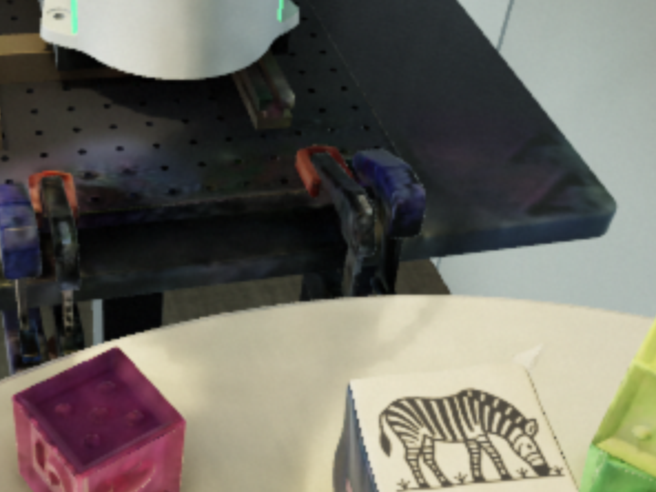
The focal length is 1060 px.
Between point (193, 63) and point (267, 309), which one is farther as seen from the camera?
point (193, 63)

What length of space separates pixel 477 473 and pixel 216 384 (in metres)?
0.171

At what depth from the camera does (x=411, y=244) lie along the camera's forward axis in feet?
2.334

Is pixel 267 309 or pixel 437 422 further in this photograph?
pixel 267 309

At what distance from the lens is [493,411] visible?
43.3cm

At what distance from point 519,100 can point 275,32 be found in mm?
206

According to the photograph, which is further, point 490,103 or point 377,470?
point 490,103

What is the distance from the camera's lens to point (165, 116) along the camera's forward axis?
0.752 meters

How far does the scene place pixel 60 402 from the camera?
0.446m

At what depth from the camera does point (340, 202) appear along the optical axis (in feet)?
2.221

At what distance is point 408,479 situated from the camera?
402 millimetres

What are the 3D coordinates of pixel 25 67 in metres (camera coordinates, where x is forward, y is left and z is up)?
(0.752, 0.215, 0.126)

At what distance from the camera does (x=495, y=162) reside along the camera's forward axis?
78.5cm

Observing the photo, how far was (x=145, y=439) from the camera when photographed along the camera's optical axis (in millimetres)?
431

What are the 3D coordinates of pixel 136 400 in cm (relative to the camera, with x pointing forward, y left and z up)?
(45.3, 8.3, -6.7)

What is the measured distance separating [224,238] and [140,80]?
0.169 metres

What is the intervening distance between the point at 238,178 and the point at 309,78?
5.46 inches
